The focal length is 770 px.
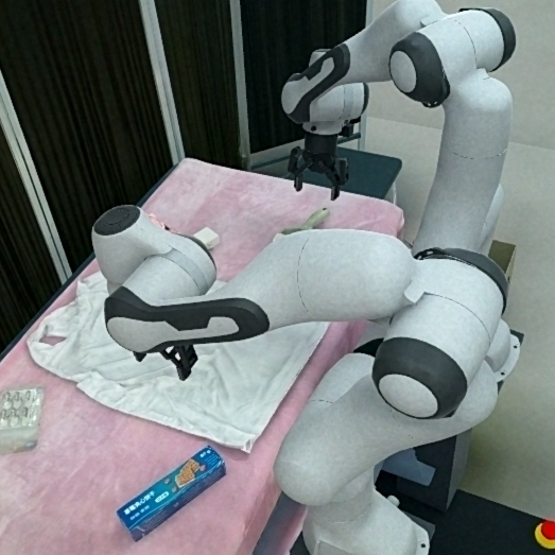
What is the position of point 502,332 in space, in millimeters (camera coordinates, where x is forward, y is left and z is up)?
(1582, -462, -113)

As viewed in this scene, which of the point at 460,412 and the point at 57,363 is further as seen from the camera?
the point at 57,363

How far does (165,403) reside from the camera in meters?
1.62

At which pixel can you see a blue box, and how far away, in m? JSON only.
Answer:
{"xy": [145, 515], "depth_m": 1.398}

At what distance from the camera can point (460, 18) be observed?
1.23 metres

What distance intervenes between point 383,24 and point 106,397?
3.094 ft

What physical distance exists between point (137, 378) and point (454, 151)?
0.84 m

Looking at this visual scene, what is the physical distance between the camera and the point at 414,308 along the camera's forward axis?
0.84 metres

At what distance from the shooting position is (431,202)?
1364 millimetres

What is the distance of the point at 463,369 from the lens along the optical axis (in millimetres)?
809

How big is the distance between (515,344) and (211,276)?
2.742 ft

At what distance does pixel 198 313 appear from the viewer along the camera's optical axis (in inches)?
36.57

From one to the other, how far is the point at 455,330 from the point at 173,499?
0.80 m

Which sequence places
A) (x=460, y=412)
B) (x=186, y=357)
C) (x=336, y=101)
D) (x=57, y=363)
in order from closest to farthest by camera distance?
(x=460, y=412) → (x=186, y=357) → (x=336, y=101) → (x=57, y=363)

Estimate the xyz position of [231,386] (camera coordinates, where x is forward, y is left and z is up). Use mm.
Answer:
(1645, 98, -235)

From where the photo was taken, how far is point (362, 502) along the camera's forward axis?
3.999 ft

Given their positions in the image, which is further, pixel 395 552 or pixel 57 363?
pixel 57 363

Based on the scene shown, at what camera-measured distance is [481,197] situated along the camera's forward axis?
1317 millimetres
